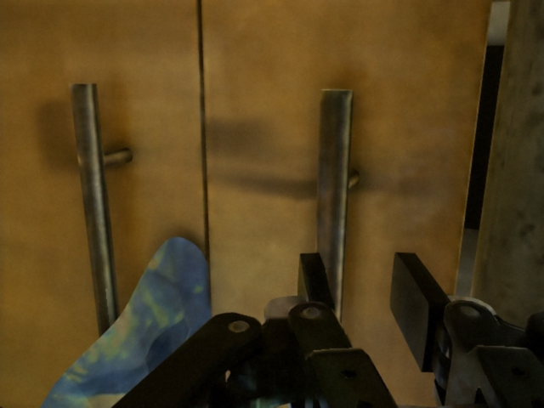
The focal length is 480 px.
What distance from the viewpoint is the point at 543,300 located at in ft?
0.522

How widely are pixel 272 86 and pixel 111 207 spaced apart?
0.394 feet

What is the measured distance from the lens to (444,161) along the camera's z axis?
0.621ft

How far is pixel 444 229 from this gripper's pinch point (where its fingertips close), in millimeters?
53

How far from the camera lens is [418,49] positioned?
18.3cm

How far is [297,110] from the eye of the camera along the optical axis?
0.210 m

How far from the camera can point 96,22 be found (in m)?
0.243

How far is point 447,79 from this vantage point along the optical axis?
0.181 meters

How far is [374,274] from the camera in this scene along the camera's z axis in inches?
8.43

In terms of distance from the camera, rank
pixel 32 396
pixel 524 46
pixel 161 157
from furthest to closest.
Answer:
pixel 32 396, pixel 161 157, pixel 524 46

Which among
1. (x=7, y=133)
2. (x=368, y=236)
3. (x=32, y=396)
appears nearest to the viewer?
(x=368, y=236)

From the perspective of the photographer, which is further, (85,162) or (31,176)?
(31,176)

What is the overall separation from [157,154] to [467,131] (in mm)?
147

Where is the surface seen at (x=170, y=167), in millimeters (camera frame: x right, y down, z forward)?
(-52, -18, 246)

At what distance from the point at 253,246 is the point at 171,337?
6.6cm

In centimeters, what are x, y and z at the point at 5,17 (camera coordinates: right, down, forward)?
(-14.7, -10.3, 26.8)

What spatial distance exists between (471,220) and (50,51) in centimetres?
65.6

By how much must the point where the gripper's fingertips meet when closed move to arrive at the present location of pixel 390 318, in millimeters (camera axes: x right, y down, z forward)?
(24, 25, 49)

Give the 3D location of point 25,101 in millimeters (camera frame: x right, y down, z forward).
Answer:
(-141, -59, 278)

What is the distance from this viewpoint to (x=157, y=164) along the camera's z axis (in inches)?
9.81

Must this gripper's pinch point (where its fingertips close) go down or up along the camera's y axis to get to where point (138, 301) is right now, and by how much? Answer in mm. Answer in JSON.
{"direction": "down", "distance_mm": 20}

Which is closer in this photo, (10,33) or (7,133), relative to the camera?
(10,33)

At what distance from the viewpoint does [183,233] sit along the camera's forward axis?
254mm

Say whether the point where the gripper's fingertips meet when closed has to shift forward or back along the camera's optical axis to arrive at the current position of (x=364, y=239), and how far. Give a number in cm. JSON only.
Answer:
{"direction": "forward", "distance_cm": 4.4}

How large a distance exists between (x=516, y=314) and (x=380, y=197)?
0.223ft

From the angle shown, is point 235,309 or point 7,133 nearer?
point 235,309

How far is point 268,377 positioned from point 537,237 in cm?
9.9
